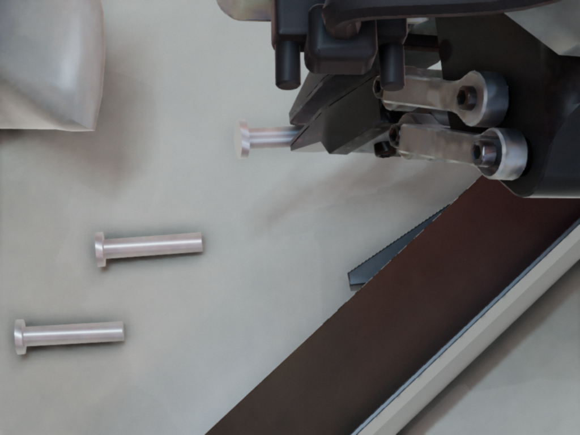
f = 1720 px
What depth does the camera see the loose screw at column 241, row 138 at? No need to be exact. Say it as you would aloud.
forty-four centimetres

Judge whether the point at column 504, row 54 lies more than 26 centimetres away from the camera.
yes

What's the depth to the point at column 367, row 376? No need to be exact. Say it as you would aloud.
forty-three centimetres

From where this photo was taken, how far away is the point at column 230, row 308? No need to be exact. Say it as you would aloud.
forty-nine centimetres

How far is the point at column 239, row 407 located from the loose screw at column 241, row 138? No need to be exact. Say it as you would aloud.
seven centimetres

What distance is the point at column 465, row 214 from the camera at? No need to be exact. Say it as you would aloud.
forty-four centimetres

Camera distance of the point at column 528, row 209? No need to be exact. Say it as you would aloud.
forty-four centimetres

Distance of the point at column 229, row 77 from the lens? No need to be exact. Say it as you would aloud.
fifty centimetres

